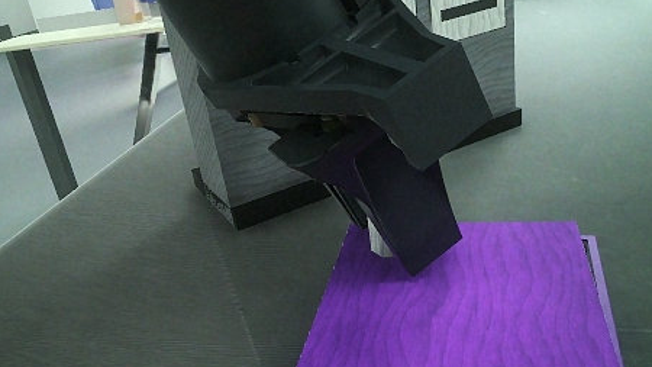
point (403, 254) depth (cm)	20.1
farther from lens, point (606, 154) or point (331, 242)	point (606, 154)
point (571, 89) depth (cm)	47.0
